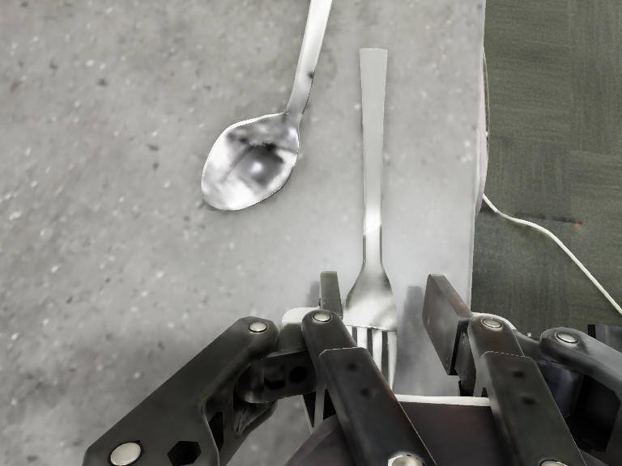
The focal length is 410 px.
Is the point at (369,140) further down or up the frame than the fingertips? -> up
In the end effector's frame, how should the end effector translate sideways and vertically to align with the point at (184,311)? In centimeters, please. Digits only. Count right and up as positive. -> [-8.3, -1.2]
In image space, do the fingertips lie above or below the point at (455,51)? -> below
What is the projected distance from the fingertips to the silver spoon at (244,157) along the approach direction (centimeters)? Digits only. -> 3.3
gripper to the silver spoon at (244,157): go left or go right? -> left
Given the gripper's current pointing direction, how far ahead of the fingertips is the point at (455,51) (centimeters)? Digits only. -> 7.7
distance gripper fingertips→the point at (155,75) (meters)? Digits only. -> 0.151
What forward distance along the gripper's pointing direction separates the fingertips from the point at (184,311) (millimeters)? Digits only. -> 6
